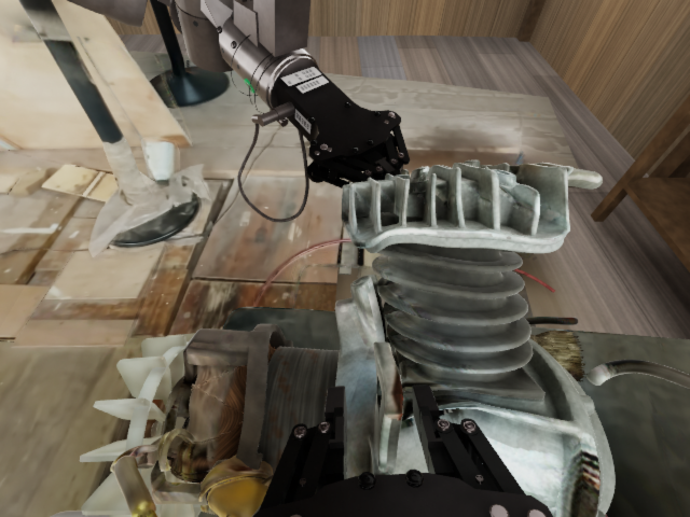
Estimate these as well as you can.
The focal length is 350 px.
range to the spot at (265, 283) = 50.3 in.
depth to the wrapped pole stand @ (175, 210) = 58.4 in.
true distance the spot at (266, 55) to the wrapped pole stand @ (175, 210) = 54.0 in.
the spot at (388, 423) camera depth = 5.8 in.
measured distance the spot at (597, 484) to the spot at (551, 378) = 2.1 in.
the spot at (551, 378) z distance from camera = 8.2 in.
the spot at (388, 423) → the spot at (265, 283) length = 46.1 in.
